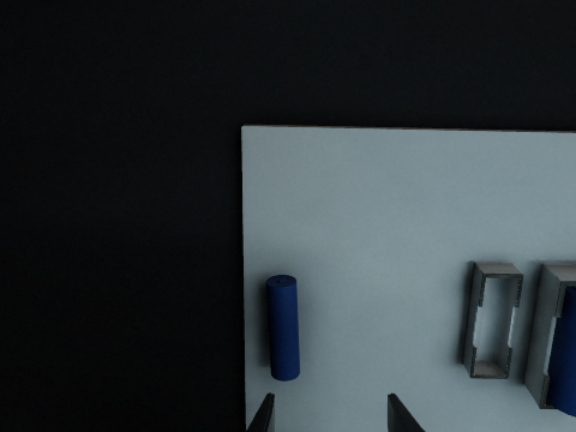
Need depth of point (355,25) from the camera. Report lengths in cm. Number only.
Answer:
23.1
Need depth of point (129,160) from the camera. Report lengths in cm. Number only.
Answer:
25.2
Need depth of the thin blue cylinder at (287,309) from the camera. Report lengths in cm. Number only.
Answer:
24.9
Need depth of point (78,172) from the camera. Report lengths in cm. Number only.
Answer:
25.5
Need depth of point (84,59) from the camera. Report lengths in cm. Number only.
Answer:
24.0
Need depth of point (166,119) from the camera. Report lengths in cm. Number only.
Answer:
24.6
